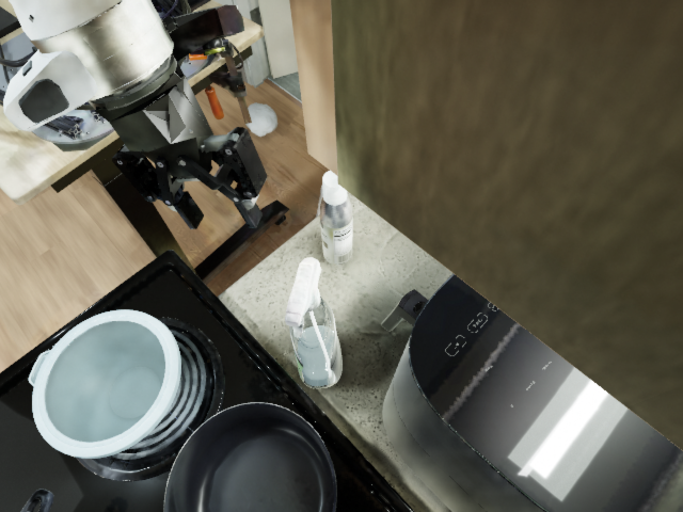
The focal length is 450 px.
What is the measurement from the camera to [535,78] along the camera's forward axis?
0.075 metres

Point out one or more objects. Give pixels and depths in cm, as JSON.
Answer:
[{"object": "light blue round kitchenware", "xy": [116, 406], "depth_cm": 53.5}, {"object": "white round blob", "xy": [265, 116], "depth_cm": 209.8}, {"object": "clear spray bottle", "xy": [322, 349], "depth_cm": 57.1}, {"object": "slim spray bottle", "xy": [337, 232], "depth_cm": 70.7}]

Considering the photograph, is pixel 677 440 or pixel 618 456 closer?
pixel 677 440

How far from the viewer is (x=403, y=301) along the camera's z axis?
59.9 centimetres

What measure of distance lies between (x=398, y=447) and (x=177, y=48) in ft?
1.762

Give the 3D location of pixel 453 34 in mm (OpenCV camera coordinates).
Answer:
(20, -39, 80)

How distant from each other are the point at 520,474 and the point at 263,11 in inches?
85.04

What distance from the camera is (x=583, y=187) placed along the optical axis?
8.1 cm

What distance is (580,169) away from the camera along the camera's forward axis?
0.079 metres

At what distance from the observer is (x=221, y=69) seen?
109.1cm

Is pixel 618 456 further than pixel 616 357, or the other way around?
pixel 618 456

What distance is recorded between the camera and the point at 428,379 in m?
0.412

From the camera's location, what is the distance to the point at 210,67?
1.032m

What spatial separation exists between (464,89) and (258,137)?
218.6 centimetres

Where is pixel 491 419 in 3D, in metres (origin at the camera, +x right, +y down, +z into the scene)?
(0.128, 0.140, 0.390)

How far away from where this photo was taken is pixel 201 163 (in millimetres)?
395

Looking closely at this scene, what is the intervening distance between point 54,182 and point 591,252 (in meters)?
1.056

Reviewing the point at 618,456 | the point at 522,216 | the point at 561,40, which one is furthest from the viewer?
the point at 618,456
